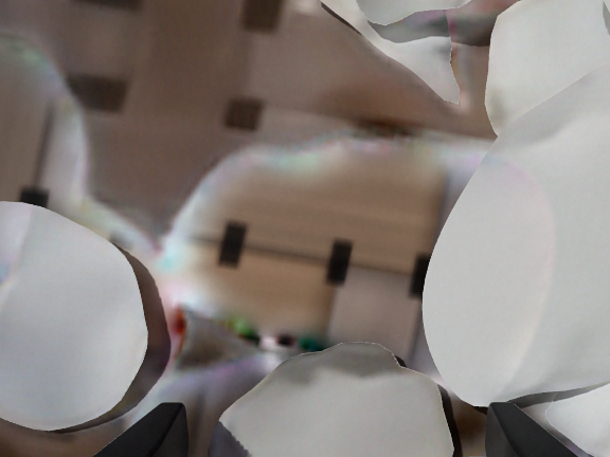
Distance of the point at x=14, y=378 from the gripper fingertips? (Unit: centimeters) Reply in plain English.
It's 6.3 cm.
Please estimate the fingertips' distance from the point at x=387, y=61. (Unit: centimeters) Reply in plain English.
My estimate: 6.9 cm.
